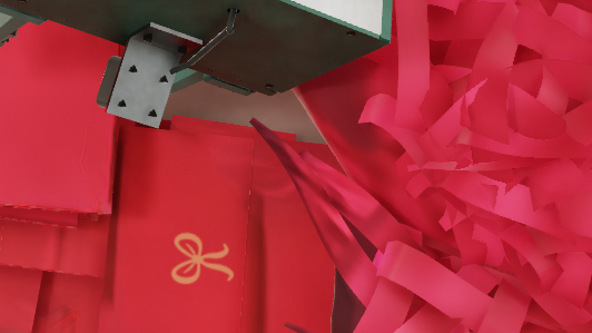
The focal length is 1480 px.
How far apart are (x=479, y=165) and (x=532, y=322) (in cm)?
7.8

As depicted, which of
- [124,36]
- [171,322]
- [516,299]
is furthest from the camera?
[171,322]

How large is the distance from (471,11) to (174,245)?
0.20 metres

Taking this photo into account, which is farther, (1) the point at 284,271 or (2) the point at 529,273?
(1) the point at 284,271

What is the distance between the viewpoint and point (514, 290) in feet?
2.30

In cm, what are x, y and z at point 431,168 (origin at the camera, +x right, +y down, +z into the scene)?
(6.3, 0.1, 68.9)

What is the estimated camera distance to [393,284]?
2.264 feet

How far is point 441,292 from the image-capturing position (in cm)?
68.6

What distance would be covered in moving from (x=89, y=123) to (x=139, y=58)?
10.9 cm

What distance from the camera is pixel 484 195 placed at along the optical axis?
0.69 meters

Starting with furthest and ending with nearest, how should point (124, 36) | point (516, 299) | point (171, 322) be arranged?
point (171, 322), point (516, 299), point (124, 36)

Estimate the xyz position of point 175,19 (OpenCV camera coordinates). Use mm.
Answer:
(-52, -63, 636)

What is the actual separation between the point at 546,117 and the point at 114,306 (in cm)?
23.6

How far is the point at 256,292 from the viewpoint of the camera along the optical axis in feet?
2.49

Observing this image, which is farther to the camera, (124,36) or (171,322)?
(171,322)

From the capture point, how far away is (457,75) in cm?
69.3

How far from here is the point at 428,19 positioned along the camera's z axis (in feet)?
2.31

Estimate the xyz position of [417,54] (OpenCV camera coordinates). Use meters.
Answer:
(0.057, -0.052, 0.688)

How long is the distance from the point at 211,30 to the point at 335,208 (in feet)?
0.37

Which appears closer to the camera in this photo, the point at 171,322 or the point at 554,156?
the point at 554,156

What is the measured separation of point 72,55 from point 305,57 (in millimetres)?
156

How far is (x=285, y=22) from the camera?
63.2cm

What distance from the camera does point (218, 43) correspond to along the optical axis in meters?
0.66
